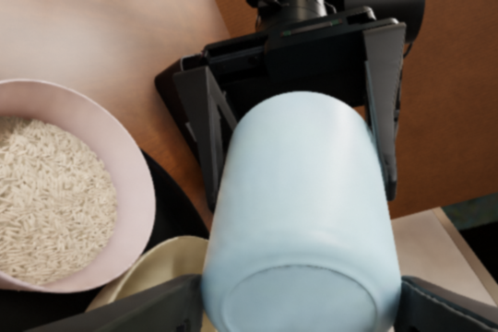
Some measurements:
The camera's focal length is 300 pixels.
the rice located at (34, 176) target offset from the fingertips: 15 centimetres to the left; 1 centimetre up; 9 centimetres forward
gripper tip distance to the pink dish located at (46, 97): 19 centimetres
